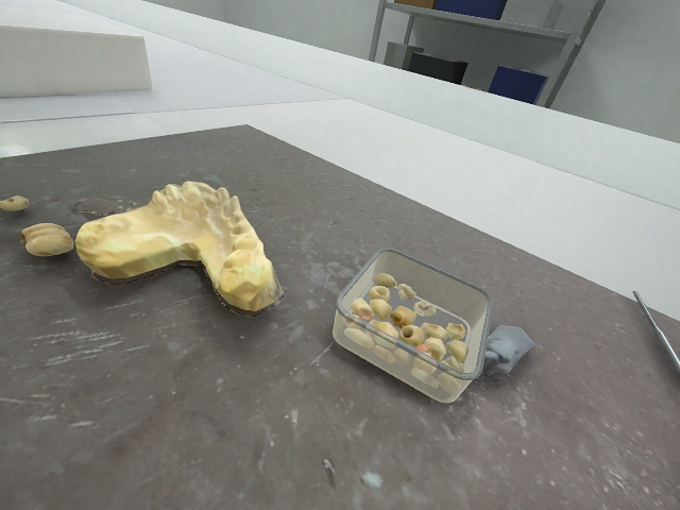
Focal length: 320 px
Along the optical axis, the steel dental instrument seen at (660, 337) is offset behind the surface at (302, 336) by 1.0 inches.
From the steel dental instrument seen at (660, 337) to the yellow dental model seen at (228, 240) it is 7.8 inches.
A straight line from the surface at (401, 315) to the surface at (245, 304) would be 2.3 inches long.
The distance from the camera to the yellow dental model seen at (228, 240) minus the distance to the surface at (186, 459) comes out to 1.6 inches.
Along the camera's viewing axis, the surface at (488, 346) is 4.9 inches out.
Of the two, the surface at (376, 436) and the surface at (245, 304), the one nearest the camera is the surface at (376, 436).
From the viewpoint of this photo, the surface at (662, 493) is 3.8 inches away.
